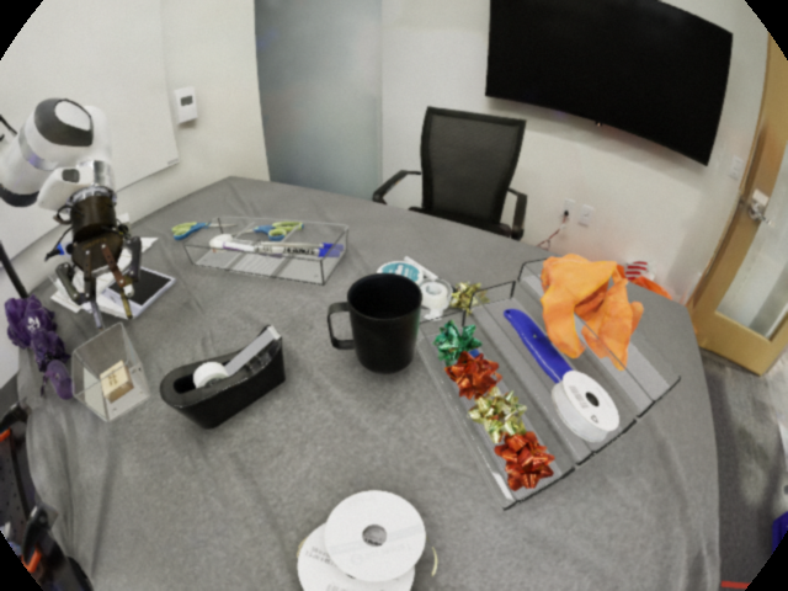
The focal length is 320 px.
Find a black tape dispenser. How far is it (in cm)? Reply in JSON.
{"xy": [264, 371], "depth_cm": 33.3}
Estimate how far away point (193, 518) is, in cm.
22.1
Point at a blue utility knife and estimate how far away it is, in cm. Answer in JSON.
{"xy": [549, 355], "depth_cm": 34.1}
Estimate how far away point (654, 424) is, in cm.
30.2
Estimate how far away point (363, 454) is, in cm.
30.3
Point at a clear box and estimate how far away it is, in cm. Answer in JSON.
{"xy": [105, 349], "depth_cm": 31.8}
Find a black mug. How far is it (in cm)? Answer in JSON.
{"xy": [376, 342], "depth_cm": 33.7}
